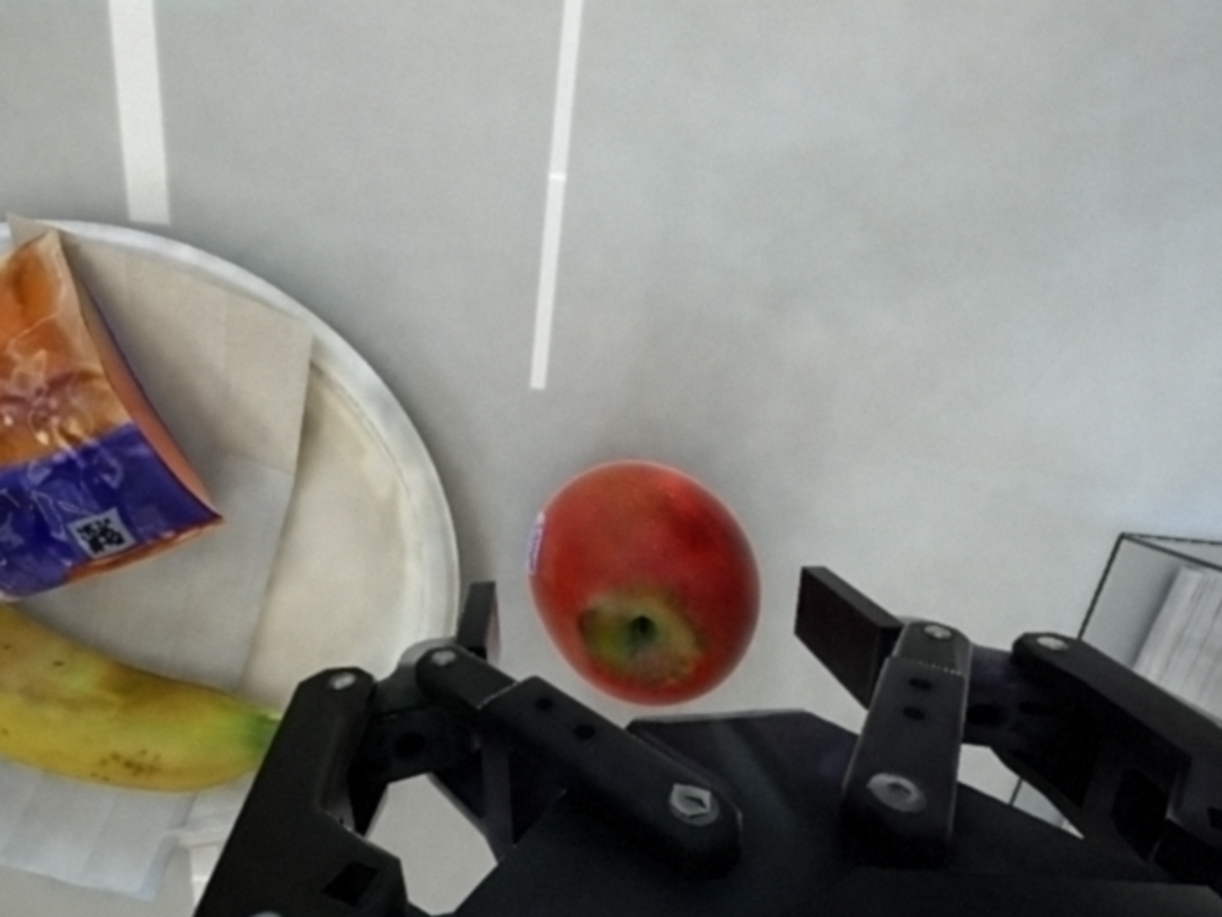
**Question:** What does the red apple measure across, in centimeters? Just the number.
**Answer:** 7.2

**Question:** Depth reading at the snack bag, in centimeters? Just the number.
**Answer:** 15.3

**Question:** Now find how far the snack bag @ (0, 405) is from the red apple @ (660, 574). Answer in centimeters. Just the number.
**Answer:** 18.2

